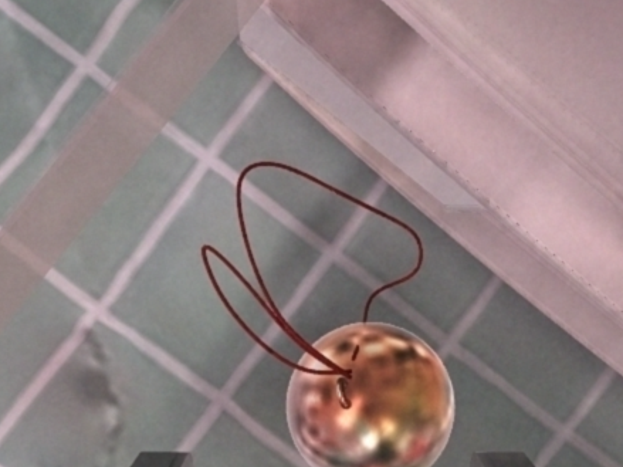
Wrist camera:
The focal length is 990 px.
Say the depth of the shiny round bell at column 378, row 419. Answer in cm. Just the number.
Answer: 15.8
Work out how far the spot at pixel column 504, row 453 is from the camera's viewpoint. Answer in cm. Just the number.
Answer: 13.2
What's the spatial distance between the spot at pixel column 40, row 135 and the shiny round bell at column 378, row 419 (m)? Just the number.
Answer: 0.136
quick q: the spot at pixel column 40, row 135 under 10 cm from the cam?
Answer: no
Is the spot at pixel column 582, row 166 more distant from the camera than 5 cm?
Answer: yes
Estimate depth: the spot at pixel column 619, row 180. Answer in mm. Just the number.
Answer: 128
